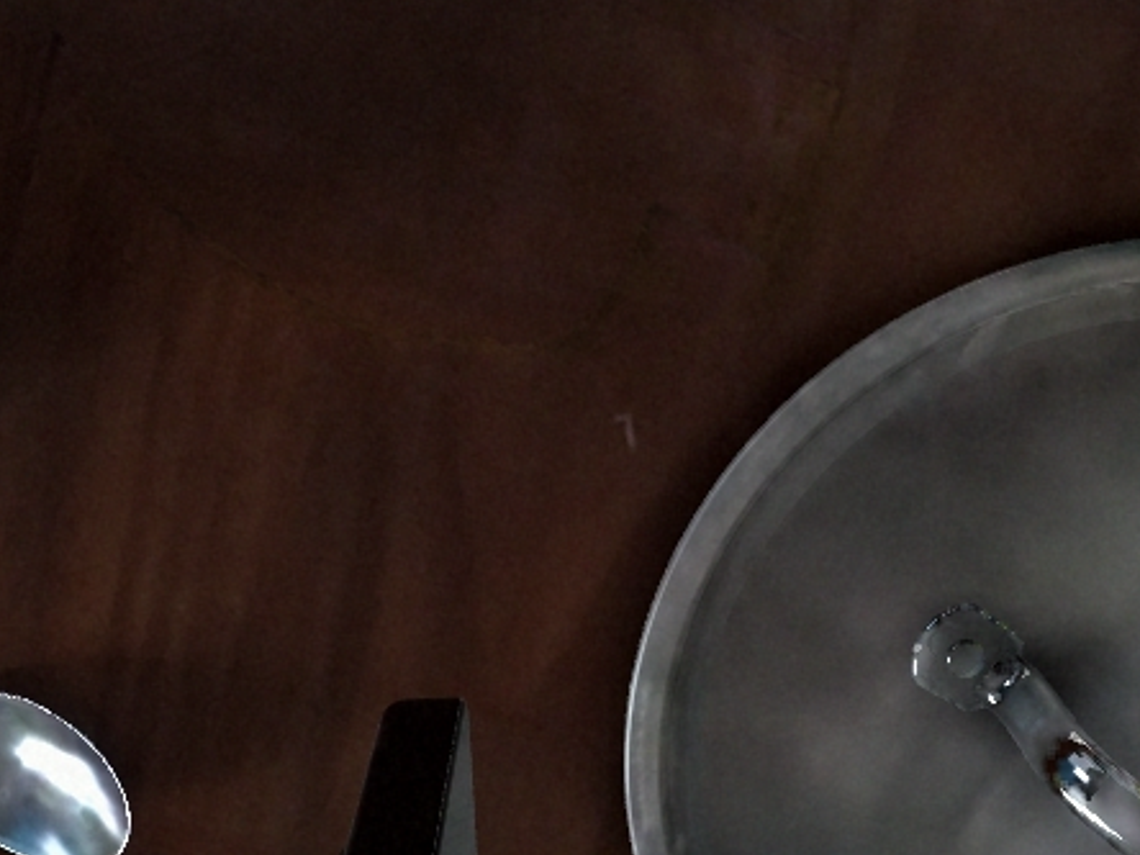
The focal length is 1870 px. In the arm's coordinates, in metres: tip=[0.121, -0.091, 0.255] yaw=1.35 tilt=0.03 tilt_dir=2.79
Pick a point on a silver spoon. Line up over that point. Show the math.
Silver spoon: at (60, 812)
Where the gripper would land: (784, 334)
Gap right in the picture ≈ -0.132 m
Gap up in the picture ≈ -0.086 m
Picture right, in the arm's axes = (cos(yaw), sin(yaw)) = (cos(1.35), sin(1.35)) = (0.219, 0.976)
Picture up, in the arm's axes = (-sin(yaw), cos(yaw)) = (-0.976, 0.219)
Move = gap right × picture right + gap up × picture up = -0.132 × (0.219, 0.976) + (-0.086) × (-0.976, 0.219) = (0.055, -0.148) m
Goal = tip + move = (0.121, -0.091) + (0.055, -0.148) = (0.176, -0.239) m
Distance to move = √(0.055² + (-0.148)²) = 0.158 m
Already lined up (within 0.02 m)? 0.158 ≥ 0.02, so no
